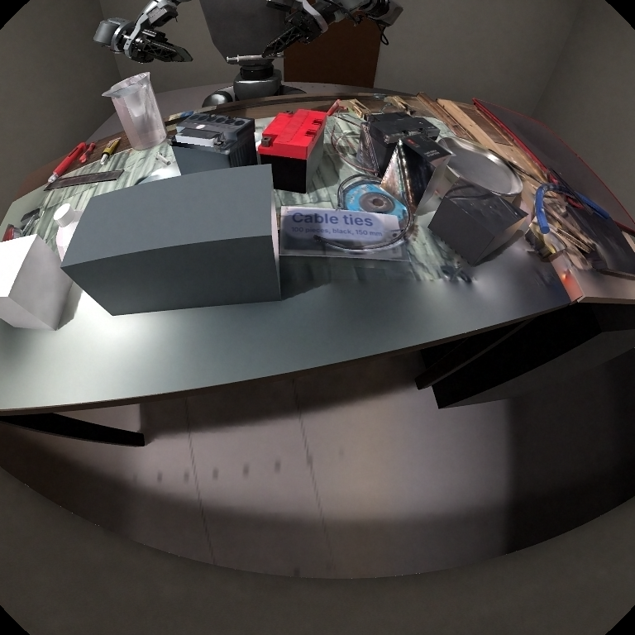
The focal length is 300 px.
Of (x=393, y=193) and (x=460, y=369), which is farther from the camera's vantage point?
(x=460, y=369)

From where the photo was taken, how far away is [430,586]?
603 millimetres

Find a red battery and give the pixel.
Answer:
(288, 166)

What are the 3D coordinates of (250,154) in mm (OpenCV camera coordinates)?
(-98, -237, 376)

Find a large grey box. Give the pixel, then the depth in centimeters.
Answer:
(140, 250), 21.7 centimeters

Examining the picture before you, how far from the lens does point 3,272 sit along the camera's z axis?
217 mm

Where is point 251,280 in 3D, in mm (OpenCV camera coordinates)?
(-64, -36, 283)

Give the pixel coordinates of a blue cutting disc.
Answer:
(361,202)

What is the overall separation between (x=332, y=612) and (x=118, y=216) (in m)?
0.936

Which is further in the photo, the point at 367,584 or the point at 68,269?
the point at 367,584

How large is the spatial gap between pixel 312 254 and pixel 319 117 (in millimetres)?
215

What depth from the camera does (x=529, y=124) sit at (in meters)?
0.564

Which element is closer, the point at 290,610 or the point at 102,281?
the point at 102,281

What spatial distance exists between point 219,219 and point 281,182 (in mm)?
193

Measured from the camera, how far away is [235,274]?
0.270 metres

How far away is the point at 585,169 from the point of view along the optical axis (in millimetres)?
513

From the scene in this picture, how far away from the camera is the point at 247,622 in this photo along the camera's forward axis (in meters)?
0.410

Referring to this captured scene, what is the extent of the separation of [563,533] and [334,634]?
1131 millimetres

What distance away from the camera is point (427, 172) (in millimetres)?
329

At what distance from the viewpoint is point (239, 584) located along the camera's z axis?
60.8 cm

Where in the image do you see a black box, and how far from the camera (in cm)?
(474, 209), 32.2 cm
